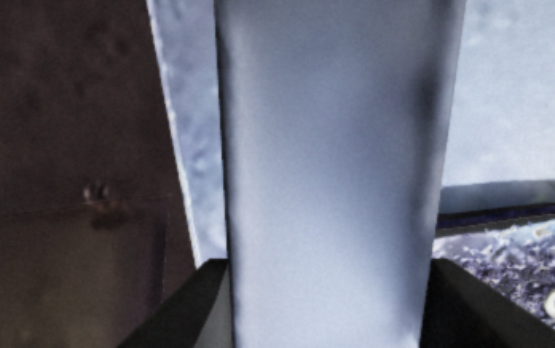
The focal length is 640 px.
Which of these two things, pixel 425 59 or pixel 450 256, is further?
pixel 450 256

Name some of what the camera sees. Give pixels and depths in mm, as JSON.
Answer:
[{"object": "small off-white ring", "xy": [549, 305], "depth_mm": 300}]

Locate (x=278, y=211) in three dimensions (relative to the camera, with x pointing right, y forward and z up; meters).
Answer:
(0.000, 0.082, -0.005)

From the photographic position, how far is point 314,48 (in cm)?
7.1

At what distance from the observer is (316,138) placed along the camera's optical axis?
76mm

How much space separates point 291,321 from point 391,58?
0.132 feet

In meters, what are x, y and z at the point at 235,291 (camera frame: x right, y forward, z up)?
(-0.006, 0.088, -0.016)

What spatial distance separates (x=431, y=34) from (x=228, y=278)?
0.135ft

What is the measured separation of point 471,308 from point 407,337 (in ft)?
0.086

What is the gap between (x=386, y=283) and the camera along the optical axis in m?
0.087

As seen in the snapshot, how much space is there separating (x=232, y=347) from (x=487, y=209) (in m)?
0.223

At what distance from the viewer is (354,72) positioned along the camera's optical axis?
7.2cm

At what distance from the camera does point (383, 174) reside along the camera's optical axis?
0.079 metres

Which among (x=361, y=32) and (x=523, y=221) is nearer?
(x=361, y=32)

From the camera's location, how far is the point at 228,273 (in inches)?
3.42

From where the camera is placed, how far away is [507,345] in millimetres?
58

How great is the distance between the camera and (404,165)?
0.078 m
